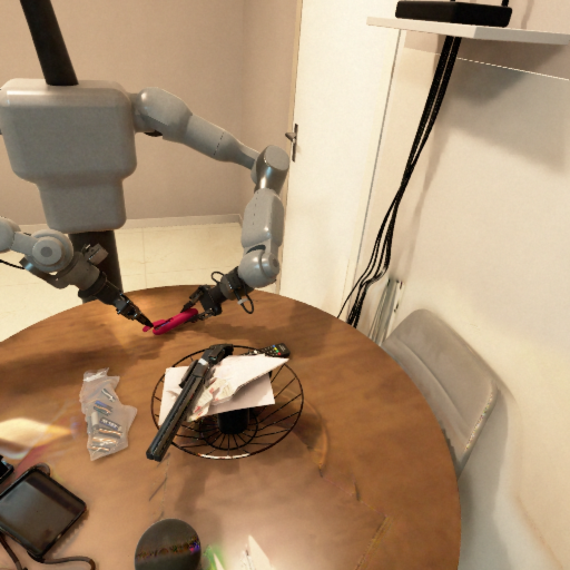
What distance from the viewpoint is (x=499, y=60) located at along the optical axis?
914 mm

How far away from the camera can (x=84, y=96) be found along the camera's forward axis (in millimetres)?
1054

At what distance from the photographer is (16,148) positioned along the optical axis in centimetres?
105.5

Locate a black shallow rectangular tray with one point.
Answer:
[37, 502]

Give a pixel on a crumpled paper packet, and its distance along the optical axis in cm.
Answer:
[198,412], 84.8 cm

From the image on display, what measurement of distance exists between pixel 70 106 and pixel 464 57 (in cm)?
93.3

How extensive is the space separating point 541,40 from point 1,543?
1237mm

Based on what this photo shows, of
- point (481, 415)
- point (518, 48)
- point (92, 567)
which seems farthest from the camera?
point (481, 415)

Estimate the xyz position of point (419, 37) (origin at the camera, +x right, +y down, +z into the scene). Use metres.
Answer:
(0.356, -0.657, 1.161)

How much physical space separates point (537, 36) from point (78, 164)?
1.033 meters

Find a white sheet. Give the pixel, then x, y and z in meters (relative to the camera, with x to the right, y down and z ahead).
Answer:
(231, 366), at (-0.115, 0.174, 0.927)

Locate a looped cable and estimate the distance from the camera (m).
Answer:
(45,560), 0.701 m

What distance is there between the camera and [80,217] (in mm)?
1209

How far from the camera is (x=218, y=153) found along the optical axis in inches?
48.00

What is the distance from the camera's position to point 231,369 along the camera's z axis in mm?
923

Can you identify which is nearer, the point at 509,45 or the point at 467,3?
the point at 467,3

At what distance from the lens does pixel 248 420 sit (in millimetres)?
951

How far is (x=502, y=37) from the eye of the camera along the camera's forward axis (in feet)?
2.373

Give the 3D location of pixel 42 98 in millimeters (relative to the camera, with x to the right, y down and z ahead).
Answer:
(-567, -437, 1024)

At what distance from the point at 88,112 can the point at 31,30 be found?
7.77 inches

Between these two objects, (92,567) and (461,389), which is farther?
(461,389)
